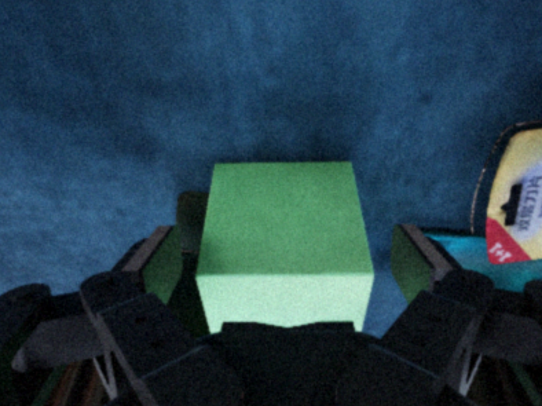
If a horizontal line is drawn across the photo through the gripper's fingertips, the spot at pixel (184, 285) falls below it.
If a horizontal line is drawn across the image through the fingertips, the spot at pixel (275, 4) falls above it.
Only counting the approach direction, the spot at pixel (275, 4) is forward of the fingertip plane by 0.7 cm.
